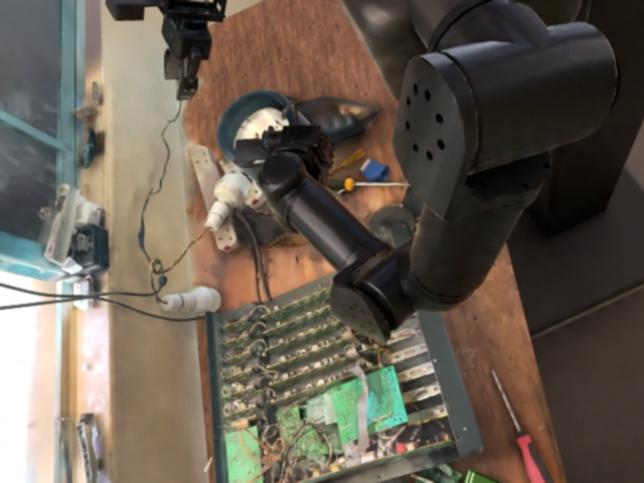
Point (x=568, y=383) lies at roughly 1.432 m from the camera.
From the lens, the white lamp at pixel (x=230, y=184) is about 1.029 m away.
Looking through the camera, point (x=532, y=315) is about 1.322 m away.
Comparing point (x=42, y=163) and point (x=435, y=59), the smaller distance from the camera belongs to point (x=435, y=59).
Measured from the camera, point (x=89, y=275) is 0.881 m away.
